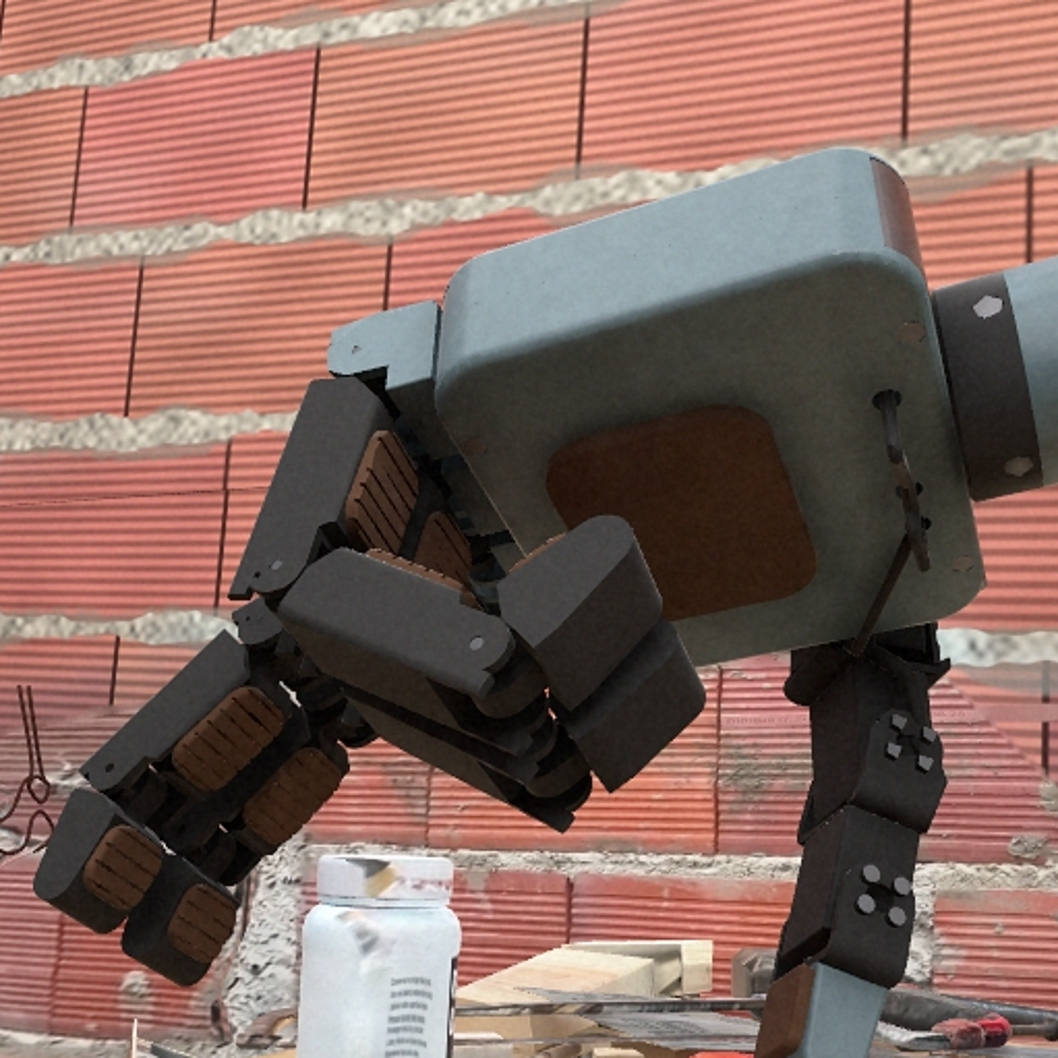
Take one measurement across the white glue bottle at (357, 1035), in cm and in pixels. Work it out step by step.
Physical size ≈ 7.1 cm
Opposite edges: (298, 1032), (453, 1040)
Size in the image = √((453 − 298)² + (1040 − 1032)²) = 155 px
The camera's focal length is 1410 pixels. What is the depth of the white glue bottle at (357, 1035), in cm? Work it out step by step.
Depth = focal length × physical size / size in the image = 1410 × 7.1 / 155 = 64.6 cm
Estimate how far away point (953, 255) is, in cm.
129.6
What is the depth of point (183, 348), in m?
1.613
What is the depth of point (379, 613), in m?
0.235
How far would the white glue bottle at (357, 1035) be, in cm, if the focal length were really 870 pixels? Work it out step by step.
Depth = focal length × physical size / size in the image = 870 × 7.1 / 155 = 39.9 cm
